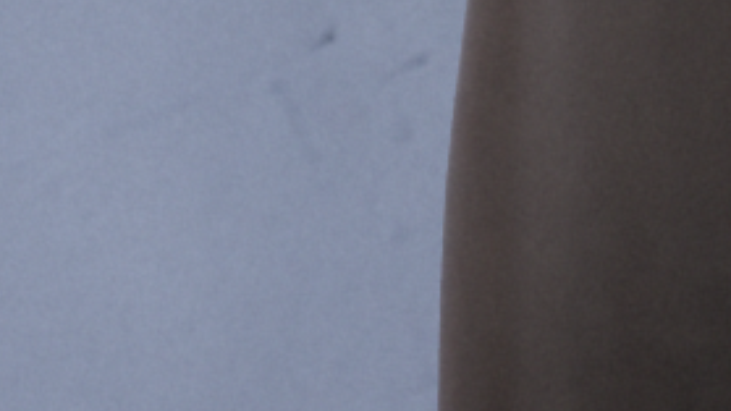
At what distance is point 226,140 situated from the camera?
0.720ft

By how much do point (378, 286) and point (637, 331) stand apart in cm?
13.5

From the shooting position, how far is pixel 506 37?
8.7 centimetres

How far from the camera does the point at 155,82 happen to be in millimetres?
219

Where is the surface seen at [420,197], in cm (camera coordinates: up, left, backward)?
(0.1, -0.6, -21.6)

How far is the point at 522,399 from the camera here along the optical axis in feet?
0.29

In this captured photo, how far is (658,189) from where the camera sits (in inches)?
3.37

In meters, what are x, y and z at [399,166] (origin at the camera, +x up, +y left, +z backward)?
(0.004, -0.004, -0.215)

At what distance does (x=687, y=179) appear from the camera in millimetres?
85

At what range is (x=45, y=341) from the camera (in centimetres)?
23.6

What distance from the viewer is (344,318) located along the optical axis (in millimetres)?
224

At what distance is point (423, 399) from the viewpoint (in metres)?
0.23

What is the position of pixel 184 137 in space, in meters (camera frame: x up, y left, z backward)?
(0.008, 0.020, -0.221)
